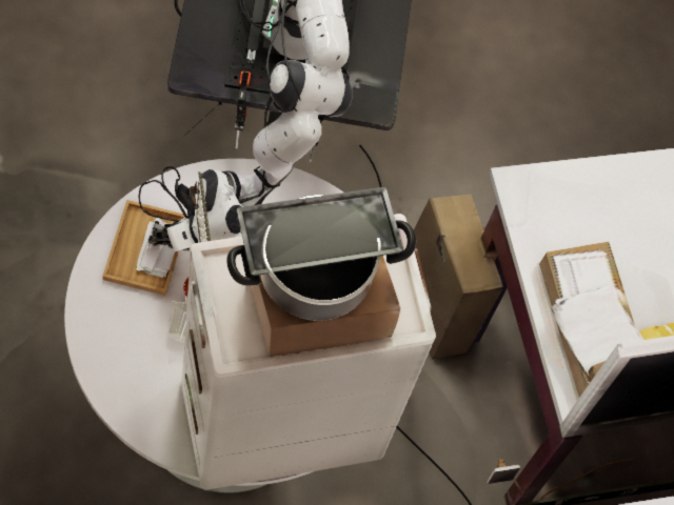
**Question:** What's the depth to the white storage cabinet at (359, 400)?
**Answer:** The white storage cabinet at (359, 400) sits about 362 centimetres away.

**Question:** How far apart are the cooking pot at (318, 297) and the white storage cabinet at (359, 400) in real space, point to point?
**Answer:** About 49 centimetres.

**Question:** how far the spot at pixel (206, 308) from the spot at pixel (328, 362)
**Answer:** Roughly 27 centimetres.

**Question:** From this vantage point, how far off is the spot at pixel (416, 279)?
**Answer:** Roughly 342 centimetres from the viewpoint.

